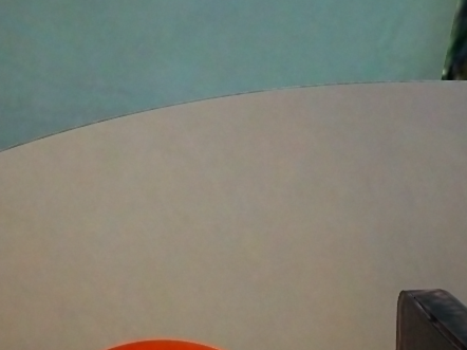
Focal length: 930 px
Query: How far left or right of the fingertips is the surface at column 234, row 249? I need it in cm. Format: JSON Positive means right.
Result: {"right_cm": 5.0}
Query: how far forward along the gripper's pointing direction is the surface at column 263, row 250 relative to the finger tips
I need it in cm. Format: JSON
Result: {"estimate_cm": 27.8}
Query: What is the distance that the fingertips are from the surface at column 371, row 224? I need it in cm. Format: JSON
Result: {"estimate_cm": 31.8}
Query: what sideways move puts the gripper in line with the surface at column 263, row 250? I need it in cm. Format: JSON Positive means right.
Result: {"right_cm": 6.4}
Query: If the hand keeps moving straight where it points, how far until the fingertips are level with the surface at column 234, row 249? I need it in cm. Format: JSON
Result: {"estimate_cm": 27.9}
